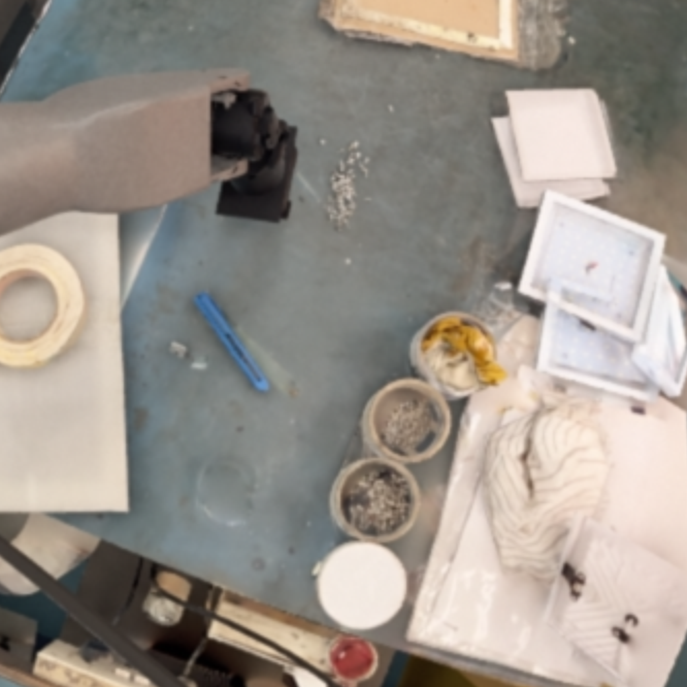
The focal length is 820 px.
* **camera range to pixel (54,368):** 32.9 inches
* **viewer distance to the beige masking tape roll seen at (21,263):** 32.6 inches
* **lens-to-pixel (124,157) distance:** 23.0 inches
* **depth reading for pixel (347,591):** 31.3 inches
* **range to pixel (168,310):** 34.7 inches
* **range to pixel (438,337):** 33.7 inches
